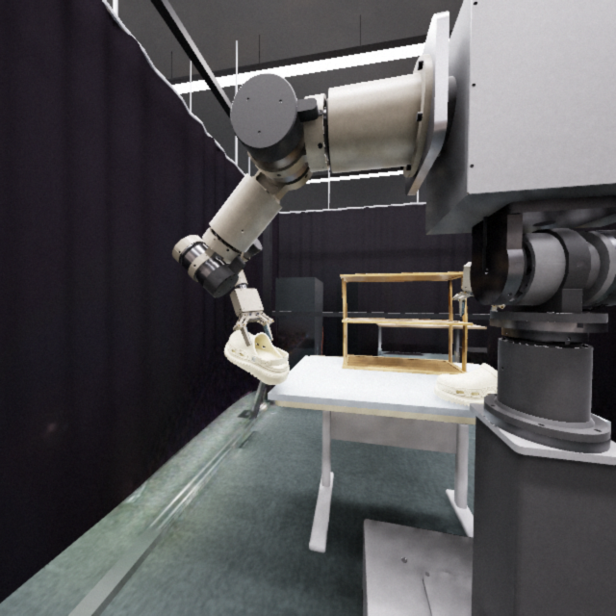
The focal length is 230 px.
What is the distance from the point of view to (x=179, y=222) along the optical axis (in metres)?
1.360

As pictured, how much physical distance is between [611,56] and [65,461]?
1.557 meters

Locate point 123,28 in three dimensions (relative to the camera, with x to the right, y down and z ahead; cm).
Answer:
(-79.6, -120.7, 101.0)

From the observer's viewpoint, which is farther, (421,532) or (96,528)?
(96,528)

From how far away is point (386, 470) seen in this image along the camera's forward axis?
1257 millimetres

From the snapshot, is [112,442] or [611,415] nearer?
[112,442]

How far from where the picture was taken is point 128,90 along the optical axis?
1.035 m

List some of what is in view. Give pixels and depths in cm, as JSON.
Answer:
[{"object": "beige clog", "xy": [273, 371], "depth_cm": 65.7}]

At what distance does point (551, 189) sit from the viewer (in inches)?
10.90

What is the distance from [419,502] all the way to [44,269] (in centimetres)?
171.7

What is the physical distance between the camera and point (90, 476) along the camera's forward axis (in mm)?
908

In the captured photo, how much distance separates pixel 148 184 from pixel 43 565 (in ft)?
4.988

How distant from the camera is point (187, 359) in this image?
57.55 inches

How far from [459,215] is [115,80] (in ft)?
4.853

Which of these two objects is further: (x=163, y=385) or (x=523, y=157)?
(x=163, y=385)

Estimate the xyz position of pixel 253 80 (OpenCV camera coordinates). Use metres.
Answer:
(-0.082, -0.344, 0.353)

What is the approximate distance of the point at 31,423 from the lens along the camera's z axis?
0.747 m

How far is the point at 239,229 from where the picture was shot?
19.42 inches
